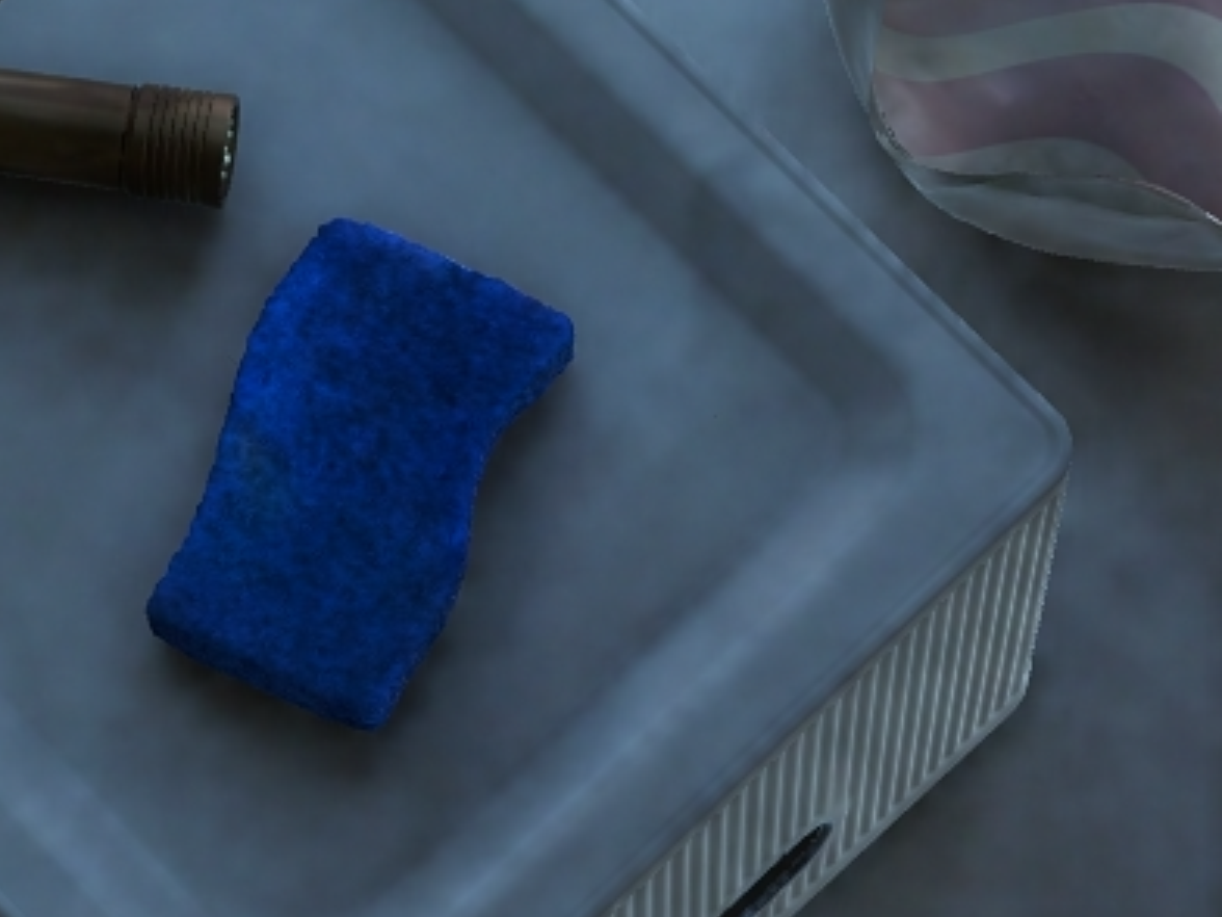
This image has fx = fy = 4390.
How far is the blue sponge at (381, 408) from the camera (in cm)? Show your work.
Physical span ~ 11.3 cm
Opposite edges: (249, 683), (453, 259)
Span in pixels = sqrt((453 - 249)**2 + (683 - 259)**2) = 471 px
Distance = focal length * physical span / span in pixels = 4390 * 11.3 / 471 = 105.3 cm
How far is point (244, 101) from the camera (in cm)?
106.6
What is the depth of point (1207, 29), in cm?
123.5
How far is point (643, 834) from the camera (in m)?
1.00
